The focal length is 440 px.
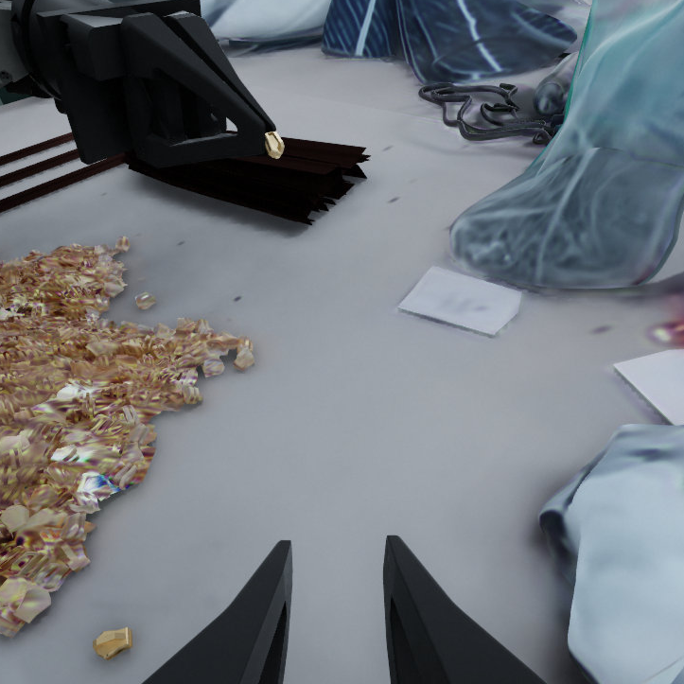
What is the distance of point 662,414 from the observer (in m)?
0.213

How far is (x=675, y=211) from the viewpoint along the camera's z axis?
25.5 cm

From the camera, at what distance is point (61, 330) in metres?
0.272

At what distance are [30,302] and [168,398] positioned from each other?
0.144m

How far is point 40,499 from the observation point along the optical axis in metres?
0.181

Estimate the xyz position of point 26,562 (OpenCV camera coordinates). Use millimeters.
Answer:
(-134, 95, 164)

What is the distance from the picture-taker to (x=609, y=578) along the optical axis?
0.411 feet

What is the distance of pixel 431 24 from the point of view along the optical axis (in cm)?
75.1

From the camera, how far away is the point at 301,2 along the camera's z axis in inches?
34.59

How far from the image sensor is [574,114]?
0.300 metres

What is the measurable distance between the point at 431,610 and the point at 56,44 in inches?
12.10

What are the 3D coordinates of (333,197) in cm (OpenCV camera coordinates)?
(-0.9, -11.2, 42.6)

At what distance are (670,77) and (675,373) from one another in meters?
0.146

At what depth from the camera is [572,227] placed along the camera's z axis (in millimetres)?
290

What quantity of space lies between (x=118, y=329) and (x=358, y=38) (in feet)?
2.308

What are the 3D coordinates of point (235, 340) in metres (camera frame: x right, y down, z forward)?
(-0.064, 0.006, 0.266)
